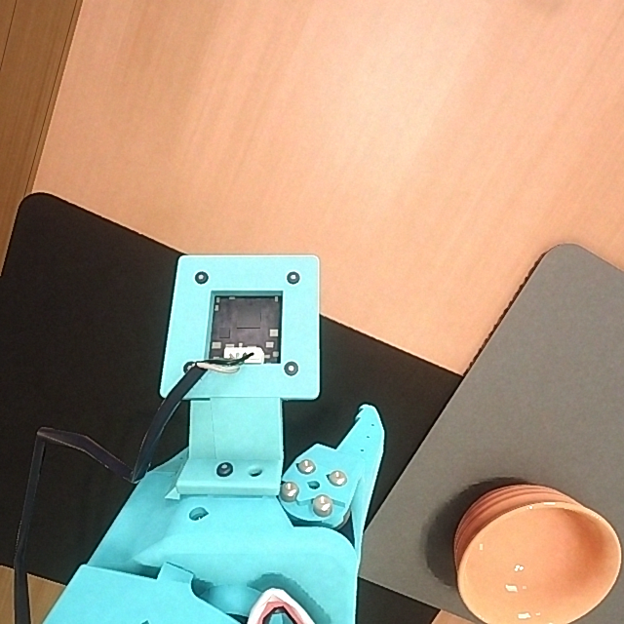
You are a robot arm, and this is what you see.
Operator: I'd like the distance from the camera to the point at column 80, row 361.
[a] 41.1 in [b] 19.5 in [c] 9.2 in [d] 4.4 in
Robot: c
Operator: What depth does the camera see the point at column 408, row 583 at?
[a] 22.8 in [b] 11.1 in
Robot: b
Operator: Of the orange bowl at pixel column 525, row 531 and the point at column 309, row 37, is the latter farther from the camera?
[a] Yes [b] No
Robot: b
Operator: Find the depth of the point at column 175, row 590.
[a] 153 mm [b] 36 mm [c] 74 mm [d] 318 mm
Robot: c
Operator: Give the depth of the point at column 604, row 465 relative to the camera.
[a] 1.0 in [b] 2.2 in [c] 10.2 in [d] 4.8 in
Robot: c
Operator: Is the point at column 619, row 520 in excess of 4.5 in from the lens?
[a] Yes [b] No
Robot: a
